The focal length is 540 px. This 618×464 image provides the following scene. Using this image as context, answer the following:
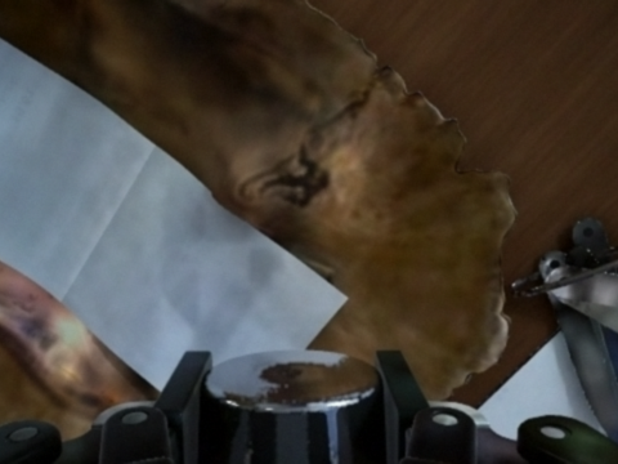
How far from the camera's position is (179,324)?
211 millimetres

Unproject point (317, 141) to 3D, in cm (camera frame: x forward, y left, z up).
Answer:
(18.1, -0.3, 3.0)

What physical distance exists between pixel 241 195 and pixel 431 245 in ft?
0.230

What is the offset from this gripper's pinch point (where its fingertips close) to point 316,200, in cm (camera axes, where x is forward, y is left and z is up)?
(3.4, -0.7, 5.4)

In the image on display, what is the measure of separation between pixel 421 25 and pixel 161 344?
0.165 m

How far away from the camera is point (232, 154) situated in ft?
0.635

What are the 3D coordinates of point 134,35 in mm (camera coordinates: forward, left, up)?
(194, 63, 71)

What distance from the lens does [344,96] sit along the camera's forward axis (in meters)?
0.179

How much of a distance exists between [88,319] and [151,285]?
0.109ft

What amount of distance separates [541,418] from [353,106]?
4.39 inches

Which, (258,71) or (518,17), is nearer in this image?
(258,71)

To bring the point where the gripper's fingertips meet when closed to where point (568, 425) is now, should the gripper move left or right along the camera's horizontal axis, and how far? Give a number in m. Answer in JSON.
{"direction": "right", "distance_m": 0.052}

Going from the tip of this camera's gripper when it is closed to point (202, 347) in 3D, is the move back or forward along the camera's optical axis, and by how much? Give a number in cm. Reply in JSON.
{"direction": "forward", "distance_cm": 5.8}

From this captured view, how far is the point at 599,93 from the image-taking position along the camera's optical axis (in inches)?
8.83

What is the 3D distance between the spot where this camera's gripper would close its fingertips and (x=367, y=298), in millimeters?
65

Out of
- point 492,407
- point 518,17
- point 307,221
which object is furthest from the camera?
point 492,407

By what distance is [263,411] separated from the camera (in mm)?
115

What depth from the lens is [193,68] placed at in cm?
19.7

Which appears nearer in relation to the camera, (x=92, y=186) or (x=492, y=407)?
(x=92, y=186)

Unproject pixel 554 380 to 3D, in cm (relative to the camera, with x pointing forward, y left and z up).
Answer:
(24.1, -10.8, -6.6)

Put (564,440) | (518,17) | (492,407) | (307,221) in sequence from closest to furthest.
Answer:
(564,440) → (307,221) → (518,17) → (492,407)

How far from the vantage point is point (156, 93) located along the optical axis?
205mm

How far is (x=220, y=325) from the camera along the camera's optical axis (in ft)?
0.686

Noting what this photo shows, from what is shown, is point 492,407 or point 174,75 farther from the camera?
point 492,407

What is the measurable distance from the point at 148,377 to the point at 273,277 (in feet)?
0.217

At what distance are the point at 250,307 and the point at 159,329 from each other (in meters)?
0.038

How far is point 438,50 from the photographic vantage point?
222 millimetres
